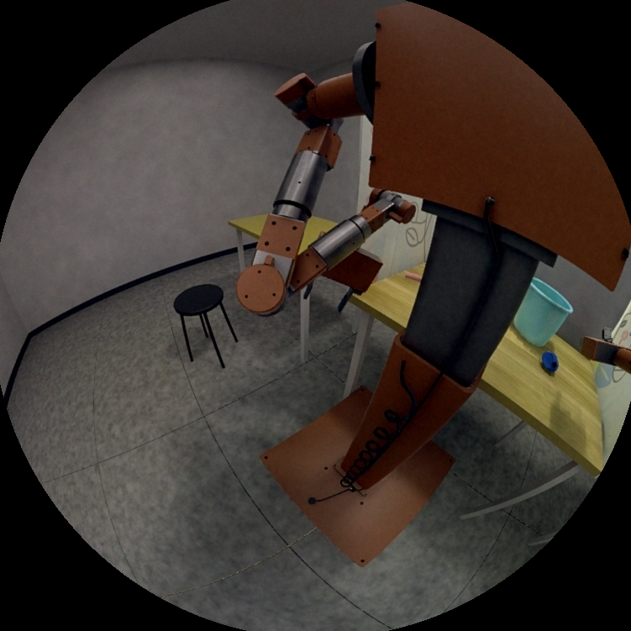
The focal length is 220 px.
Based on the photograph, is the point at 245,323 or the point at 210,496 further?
the point at 245,323

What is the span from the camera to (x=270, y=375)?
133.0 centimetres

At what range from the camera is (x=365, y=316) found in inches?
27.95

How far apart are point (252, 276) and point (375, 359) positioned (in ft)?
4.397

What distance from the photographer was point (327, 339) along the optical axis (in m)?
1.612

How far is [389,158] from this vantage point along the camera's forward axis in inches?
7.19

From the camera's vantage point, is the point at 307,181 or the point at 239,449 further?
the point at 239,449

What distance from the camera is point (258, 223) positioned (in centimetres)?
144.4

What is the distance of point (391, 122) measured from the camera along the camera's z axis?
158 mm

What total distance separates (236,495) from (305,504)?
40.2 cm

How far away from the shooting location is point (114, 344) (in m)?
1.379

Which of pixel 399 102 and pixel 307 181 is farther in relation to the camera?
pixel 307 181

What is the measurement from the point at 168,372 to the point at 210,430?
0.558 m

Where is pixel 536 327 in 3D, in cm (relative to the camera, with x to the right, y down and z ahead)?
(72.6, 4.1, 48.0)

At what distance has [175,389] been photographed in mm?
1161

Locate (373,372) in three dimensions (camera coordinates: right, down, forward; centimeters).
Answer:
(37.1, 36.7, 137.5)

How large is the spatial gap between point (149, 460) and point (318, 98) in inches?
59.26

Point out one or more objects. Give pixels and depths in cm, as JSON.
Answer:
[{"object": "stool", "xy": [194, 298], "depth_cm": 116.8}]
